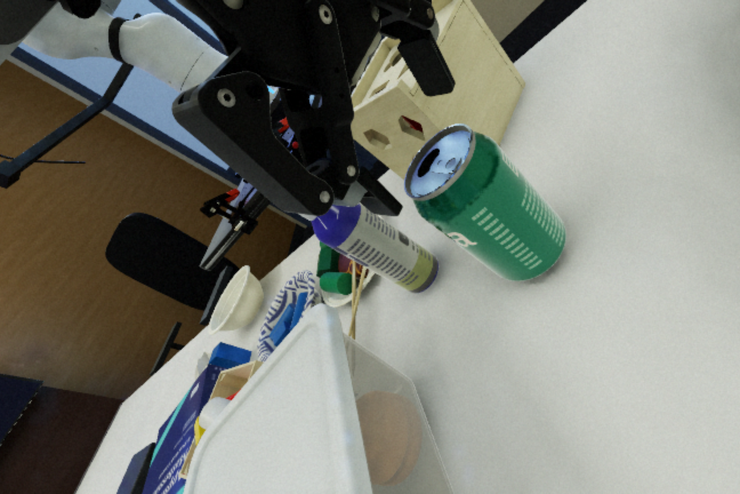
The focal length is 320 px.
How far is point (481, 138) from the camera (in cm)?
18.9
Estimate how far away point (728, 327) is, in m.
0.161
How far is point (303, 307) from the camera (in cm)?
47.2
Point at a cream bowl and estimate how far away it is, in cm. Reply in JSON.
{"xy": [238, 315], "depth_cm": 64.4}
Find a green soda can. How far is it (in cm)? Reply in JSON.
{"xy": [471, 164], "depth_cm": 18.0}
